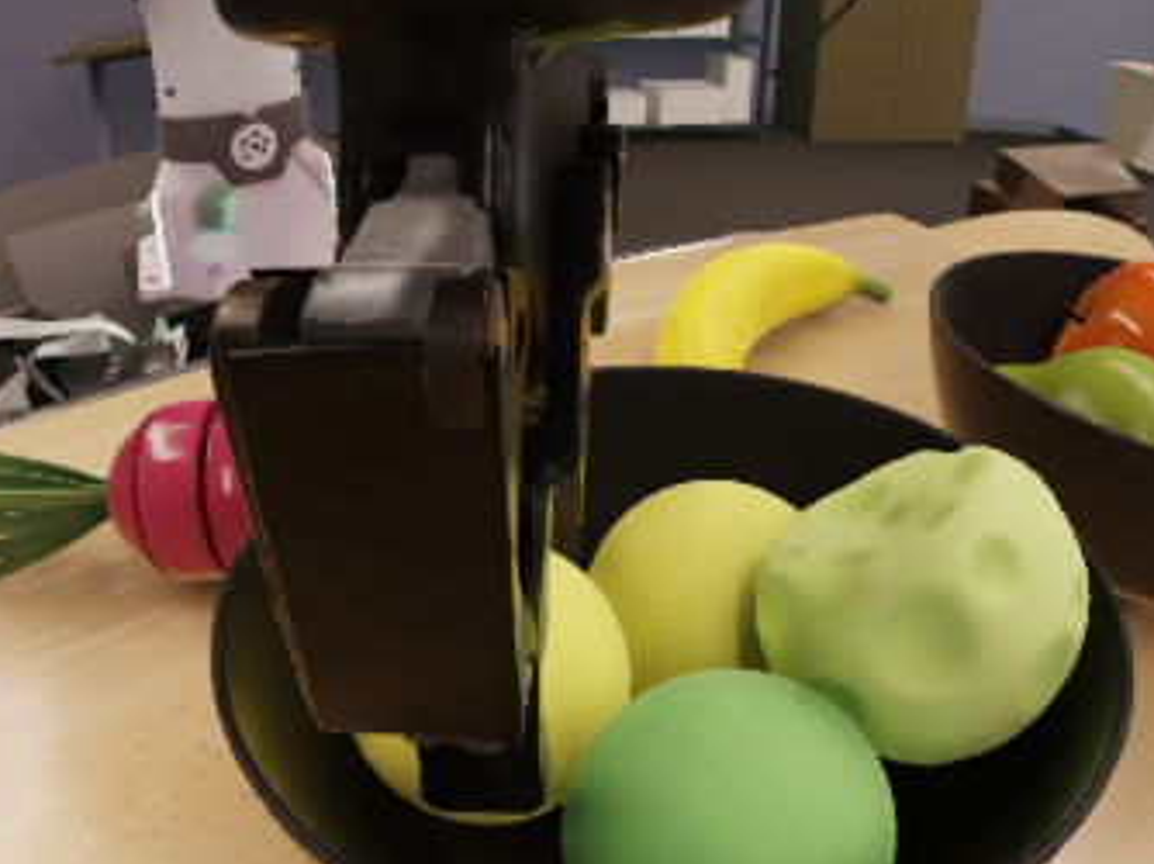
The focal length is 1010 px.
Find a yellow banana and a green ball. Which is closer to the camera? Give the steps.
Yellow banana: at (713, 305), depth ≈ 37.0 cm
Green ball: at (685, 851), depth ≈ 14.7 cm
Comparison: 14.7 < 37.0
Answer: green ball
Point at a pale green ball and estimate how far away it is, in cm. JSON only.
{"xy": [934, 654], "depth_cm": 16.5}
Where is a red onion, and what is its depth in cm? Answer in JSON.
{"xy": [53, 502], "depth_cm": 24.9}
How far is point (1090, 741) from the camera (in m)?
0.166
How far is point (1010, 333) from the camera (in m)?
0.366
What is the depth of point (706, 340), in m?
0.353
